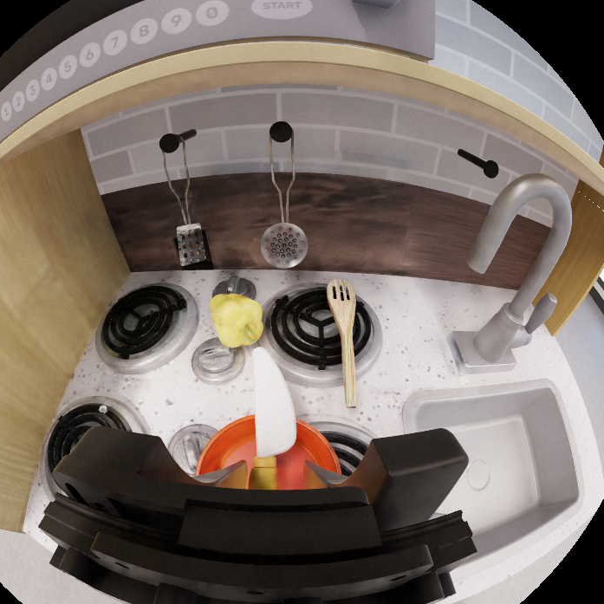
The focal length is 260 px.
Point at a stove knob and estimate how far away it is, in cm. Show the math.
Location: (218, 360)
Opposite edges: (197, 356), (235, 356)
Size in pixels = 235 - 197 = 38 px
Actual size ≈ 3.6 cm
Depth = focal length × actual size / size in pixels = 260 × 3.6 / 38 = 24.6 cm
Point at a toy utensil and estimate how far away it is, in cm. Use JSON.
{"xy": [264, 474], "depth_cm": 13.9}
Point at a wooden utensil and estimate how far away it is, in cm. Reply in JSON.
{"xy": [344, 325], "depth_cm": 24.6}
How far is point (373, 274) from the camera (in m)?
0.33
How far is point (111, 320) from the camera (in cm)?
26.8
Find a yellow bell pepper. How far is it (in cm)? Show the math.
Location: (246, 318)
Opposite edges: (236, 294), (236, 346)
Size in pixels = 346 - 294 = 52 px
Actual size ≈ 4.9 cm
Depth = focal length × actual size / size in pixels = 260 × 4.9 / 52 = 24.5 cm
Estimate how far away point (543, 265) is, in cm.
13.1
